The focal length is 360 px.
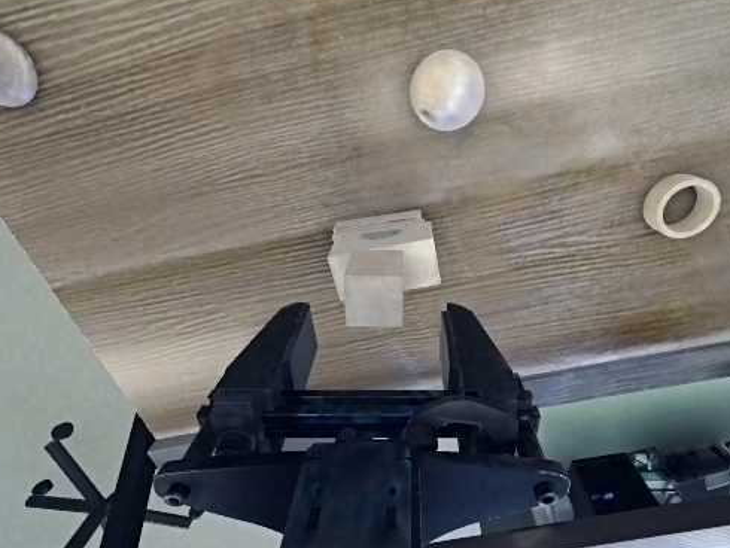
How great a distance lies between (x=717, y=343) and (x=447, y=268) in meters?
0.24

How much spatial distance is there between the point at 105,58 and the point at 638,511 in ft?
1.31

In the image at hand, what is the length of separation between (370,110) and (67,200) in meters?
0.22

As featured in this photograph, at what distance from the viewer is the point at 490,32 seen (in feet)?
0.63

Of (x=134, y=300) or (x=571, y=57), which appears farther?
(x=134, y=300)

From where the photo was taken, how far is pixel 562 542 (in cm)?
19.2

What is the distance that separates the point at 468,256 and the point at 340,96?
0.14 m

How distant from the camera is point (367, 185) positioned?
0.805 feet

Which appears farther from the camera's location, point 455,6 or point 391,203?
point 391,203

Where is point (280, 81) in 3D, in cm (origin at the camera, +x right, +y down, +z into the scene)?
(-5.1, -12.0, 22.1)

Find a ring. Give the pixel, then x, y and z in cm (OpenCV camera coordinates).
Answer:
[711,197], at (22.8, -5.1, 20.9)

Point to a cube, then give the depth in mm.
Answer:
(377, 274), 176 mm

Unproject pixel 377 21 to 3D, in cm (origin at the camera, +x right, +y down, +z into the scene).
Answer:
(0.8, -14.8, 19.9)

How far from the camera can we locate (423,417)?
0.10 metres

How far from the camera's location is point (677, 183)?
20.7 centimetres

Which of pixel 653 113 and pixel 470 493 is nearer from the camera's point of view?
pixel 470 493

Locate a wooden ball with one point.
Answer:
(440, 79)

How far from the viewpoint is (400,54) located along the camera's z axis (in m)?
0.20

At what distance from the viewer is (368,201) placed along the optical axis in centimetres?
25.1

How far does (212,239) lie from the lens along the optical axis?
0.28 meters
